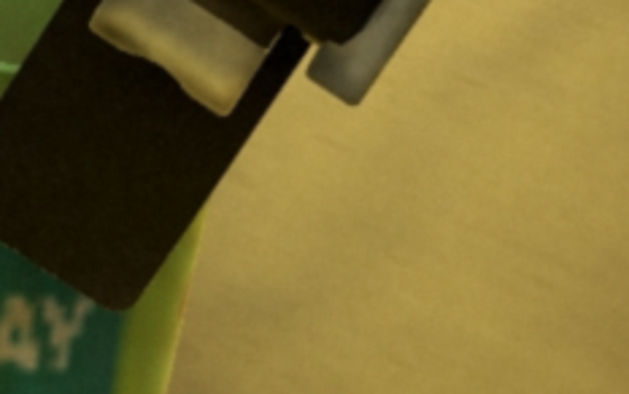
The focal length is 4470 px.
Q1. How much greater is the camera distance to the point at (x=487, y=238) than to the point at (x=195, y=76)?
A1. 15.7 cm.

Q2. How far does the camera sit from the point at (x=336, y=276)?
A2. 55.2 cm.

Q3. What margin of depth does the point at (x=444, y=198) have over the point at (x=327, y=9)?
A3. 18.8 cm.

